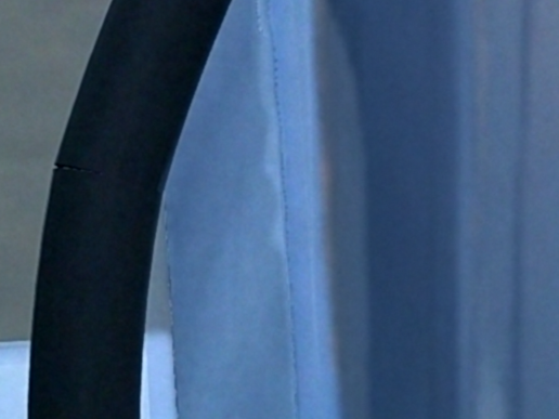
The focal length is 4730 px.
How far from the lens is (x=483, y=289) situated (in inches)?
24.43

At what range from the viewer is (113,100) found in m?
0.62

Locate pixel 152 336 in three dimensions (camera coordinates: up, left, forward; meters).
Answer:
(-0.022, 0.022, 0.823)

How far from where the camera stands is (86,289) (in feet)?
2.04

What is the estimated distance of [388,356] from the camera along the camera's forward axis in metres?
0.64

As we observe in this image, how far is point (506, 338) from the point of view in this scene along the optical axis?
2.047 feet

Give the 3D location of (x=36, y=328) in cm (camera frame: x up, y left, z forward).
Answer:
(-1.6, 3.2, 62.6)

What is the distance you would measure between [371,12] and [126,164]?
4.0cm

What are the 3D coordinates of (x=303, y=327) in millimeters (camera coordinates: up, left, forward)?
(-17, -3, 674)

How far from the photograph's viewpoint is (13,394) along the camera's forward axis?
3.675 feet

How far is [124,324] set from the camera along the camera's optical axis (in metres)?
0.62

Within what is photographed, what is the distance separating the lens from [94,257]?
0.62 meters

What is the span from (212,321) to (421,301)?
0.214 ft

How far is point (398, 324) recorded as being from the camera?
2.070 ft

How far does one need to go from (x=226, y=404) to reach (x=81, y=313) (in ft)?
0.20
